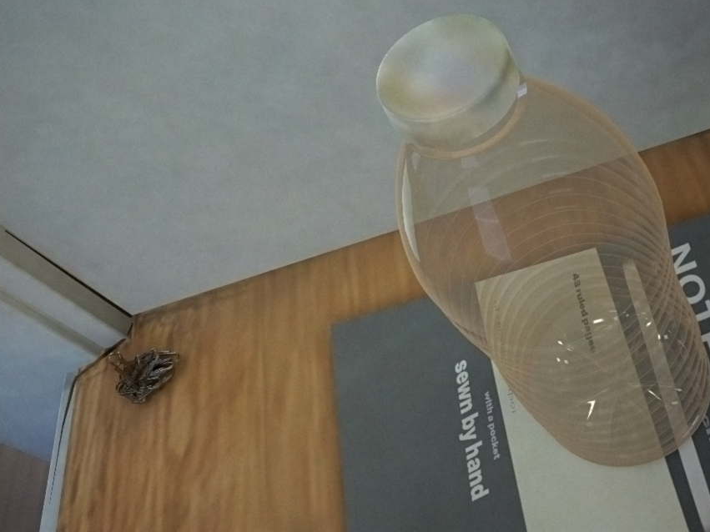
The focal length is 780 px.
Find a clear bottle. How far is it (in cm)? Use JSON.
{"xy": [596, 340], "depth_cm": 19.8}
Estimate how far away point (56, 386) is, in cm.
46.8
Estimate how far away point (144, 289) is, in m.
0.42
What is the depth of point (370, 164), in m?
0.36
